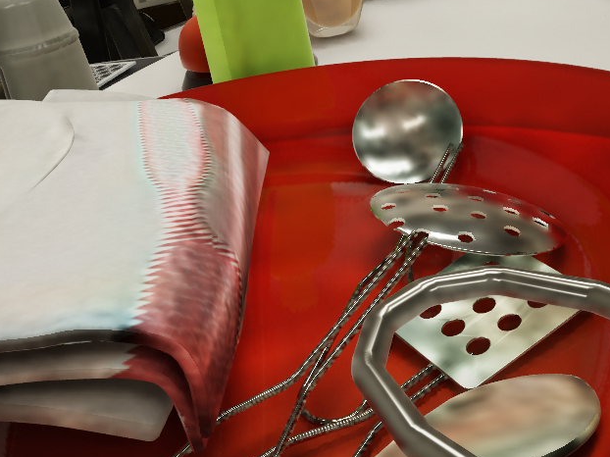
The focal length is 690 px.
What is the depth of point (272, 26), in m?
0.280
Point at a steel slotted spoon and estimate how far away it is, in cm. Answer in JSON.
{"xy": [437, 224], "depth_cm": 15.2}
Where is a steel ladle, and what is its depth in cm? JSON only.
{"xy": [387, 146], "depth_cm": 21.7}
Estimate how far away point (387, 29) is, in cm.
38.6
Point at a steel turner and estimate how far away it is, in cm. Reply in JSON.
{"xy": [424, 336], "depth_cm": 13.7}
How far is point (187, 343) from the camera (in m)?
0.101
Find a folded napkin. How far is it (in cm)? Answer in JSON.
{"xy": [0, 248], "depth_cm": 13.1}
